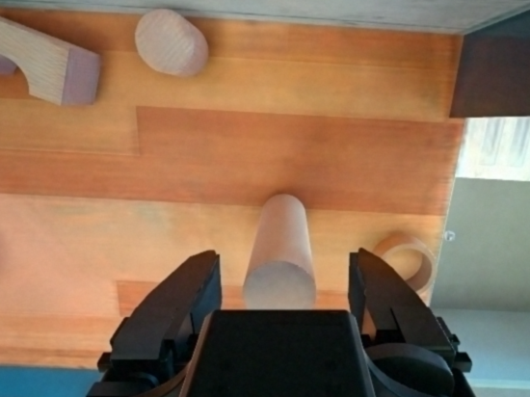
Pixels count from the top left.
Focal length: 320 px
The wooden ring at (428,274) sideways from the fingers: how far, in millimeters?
right by 92
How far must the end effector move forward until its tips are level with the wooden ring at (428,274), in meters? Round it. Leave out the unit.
0.06
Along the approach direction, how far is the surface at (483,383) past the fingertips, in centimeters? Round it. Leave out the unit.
6
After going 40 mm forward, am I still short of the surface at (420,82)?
yes
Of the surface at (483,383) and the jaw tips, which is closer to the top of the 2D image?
the jaw tips
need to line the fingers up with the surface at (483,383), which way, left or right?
right
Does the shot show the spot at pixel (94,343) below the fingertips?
yes
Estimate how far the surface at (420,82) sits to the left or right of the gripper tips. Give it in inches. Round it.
right by 3
